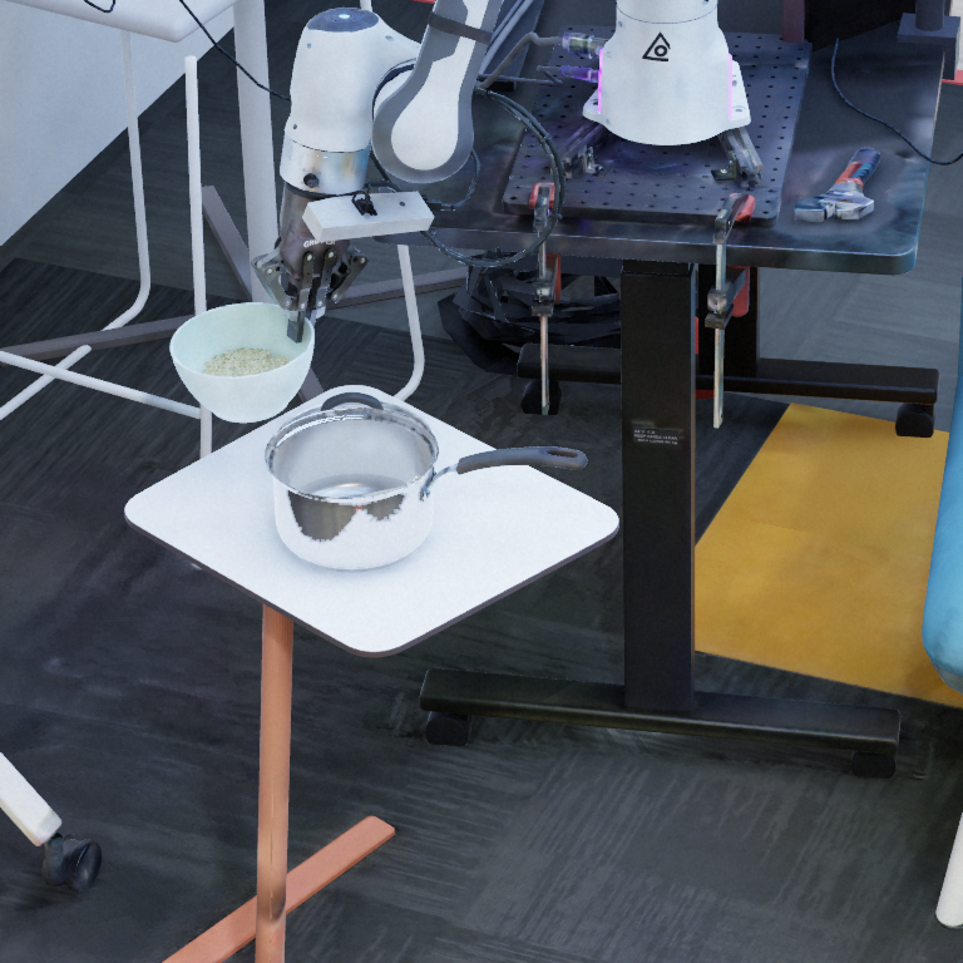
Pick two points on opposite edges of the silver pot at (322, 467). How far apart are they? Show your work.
Real span: about 30.5 cm
Opposite edges: (274, 504), (574, 450)
Span in the image = sqrt((574 - 274)^2 + (504 - 450)^2) = 305 px
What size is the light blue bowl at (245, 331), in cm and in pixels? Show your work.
Real span: about 14.1 cm
Opposite edges: (173, 362), (310, 362)
Span in the image = 310 - 173 = 137 px
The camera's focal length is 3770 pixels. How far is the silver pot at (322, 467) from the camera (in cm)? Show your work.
Distance from the camera = focal length * real span / span in the image = 3770 * 30.5 / 305 = 377.0 cm
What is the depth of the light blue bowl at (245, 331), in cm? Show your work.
Distance from the camera = focal length * real span / span in the image = 3770 * 14.1 / 137 = 388.0 cm
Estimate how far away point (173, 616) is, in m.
4.832
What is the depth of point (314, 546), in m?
3.759
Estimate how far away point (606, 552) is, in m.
4.929
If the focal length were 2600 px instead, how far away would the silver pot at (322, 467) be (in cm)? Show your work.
Distance from the camera = focal length * real span / span in the image = 2600 * 30.5 / 305 = 260.0 cm
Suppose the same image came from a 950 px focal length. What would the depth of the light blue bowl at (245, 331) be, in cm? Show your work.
Distance from the camera = focal length * real span / span in the image = 950 * 14.1 / 137 = 97.8 cm
